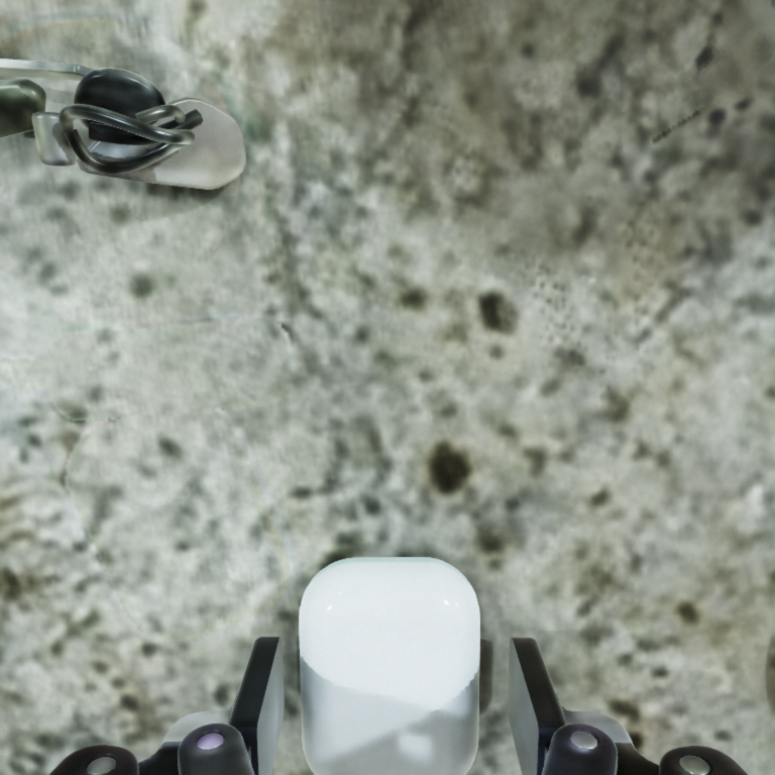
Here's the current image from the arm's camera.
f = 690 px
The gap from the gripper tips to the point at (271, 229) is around 11.4 cm.
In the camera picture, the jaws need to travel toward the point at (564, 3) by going up.
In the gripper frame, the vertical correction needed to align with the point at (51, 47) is 15.1 cm up.
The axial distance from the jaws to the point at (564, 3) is 0.7 cm.
